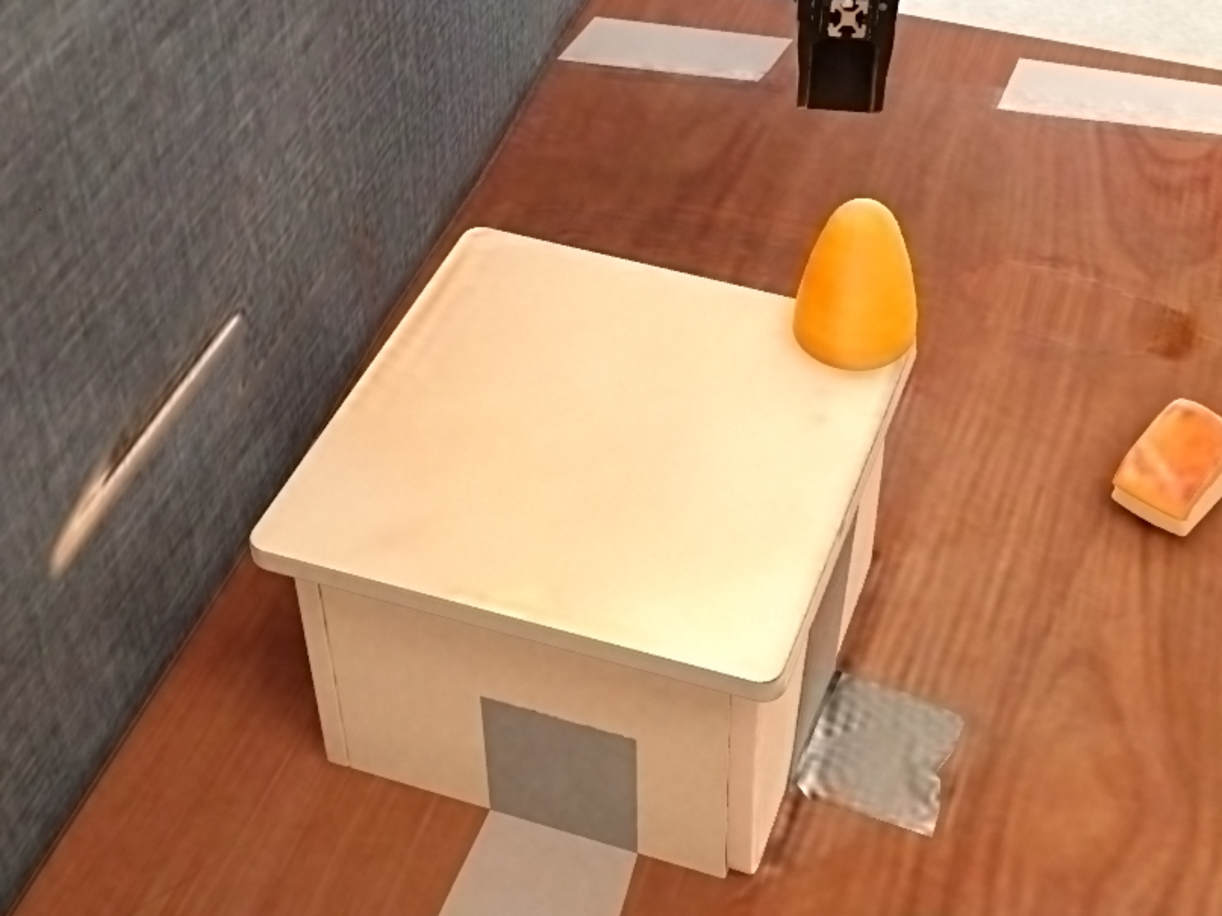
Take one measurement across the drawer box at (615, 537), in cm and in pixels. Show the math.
Physical size ≈ 19.9 cm
Edges: (511, 233), (728, 867)
Size in pixels = √((728 − 511)² + (867 − 233)²) = 670 px
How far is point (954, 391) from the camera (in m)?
0.713
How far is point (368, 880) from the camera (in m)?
0.551
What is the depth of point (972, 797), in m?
0.581
